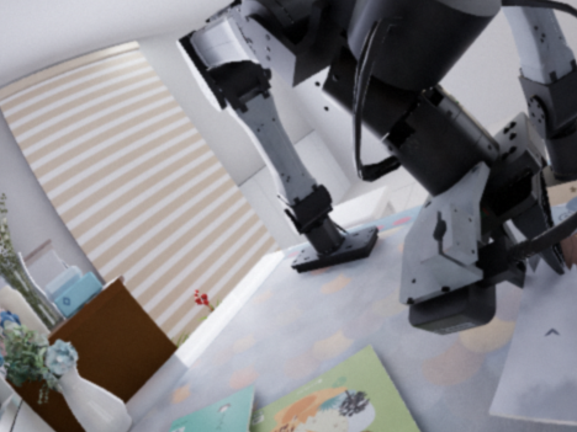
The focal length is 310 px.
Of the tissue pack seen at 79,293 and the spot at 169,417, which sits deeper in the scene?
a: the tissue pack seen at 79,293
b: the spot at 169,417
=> a
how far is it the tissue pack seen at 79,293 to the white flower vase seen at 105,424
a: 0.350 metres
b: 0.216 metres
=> a
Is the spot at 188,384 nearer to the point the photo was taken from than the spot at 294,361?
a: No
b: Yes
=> a
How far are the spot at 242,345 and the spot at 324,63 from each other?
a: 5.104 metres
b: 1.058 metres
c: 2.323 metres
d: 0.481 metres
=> d
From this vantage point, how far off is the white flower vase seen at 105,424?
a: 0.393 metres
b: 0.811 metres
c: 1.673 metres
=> a
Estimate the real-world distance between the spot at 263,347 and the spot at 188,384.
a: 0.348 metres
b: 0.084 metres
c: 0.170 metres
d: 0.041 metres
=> c
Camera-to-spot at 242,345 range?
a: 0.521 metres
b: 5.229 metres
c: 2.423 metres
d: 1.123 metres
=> a
